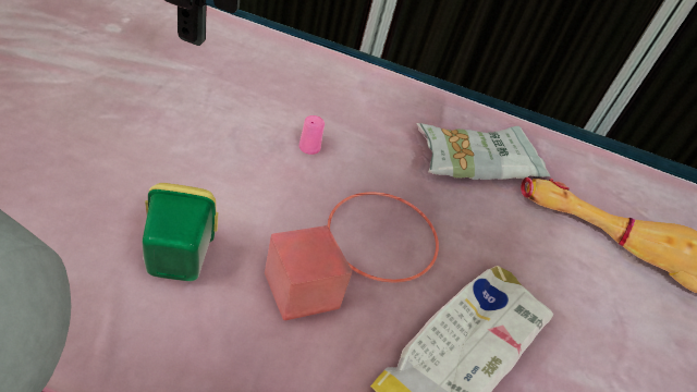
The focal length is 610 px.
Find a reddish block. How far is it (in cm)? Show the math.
Position in the image: (316, 284)
Edge pixels: (299, 229), (317, 313)
Size in pixels = √((317 − 299)² + (313 − 229)²) = 86 px
Actual size ≈ 9.5 cm
Distance from the camera = focal length × actual size / size in pixels = 610 × 9.5 / 86 = 67.4 cm
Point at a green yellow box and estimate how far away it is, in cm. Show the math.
Position in the image: (169, 249)
Edge pixels: (176, 279), (183, 185)
Size in pixels = √((183 − 176)² + (279 − 185)²) = 94 px
Actual size ≈ 10.4 cm
Distance from the camera = focal length × actual size / size in pixels = 610 × 10.4 / 94 = 67.5 cm
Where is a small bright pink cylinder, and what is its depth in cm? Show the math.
Position in the image: (310, 134)
Edge pixels: (308, 153), (316, 115)
Size in pixels = √((316 − 308)² + (153 − 115)²) = 39 px
Actual size ≈ 5.3 cm
Distance from the camera = focal length × actual size / size in pixels = 610 × 5.3 / 39 = 82.9 cm
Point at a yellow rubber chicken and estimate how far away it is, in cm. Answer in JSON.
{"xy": [677, 246], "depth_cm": 79.2}
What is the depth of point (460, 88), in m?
1.04
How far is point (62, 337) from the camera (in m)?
0.25
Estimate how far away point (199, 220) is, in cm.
63.0
